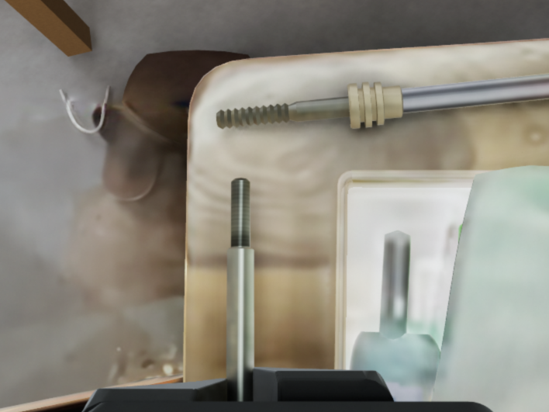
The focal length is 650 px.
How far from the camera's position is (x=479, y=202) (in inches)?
6.94

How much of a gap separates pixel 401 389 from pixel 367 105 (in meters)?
0.086

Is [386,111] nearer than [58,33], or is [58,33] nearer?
[386,111]

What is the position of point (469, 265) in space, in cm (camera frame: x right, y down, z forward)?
(5.1, 1.6, 17.4)

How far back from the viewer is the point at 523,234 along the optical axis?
16.8 cm

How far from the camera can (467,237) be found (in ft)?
0.578

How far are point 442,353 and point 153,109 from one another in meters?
0.757

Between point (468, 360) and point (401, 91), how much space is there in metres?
0.086

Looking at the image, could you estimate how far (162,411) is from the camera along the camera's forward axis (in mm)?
107

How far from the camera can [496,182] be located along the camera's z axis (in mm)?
175

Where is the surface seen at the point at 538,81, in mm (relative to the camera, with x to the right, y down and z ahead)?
(82, -39, 205)

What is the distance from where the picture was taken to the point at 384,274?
7.53 inches

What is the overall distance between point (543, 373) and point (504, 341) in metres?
0.011

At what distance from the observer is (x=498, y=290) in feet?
0.551

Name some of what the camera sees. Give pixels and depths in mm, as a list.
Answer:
- silver rod [243,286]: 189 mm

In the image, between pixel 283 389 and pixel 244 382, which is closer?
pixel 283 389

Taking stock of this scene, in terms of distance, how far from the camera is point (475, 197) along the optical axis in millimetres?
177

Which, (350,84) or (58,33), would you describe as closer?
(350,84)
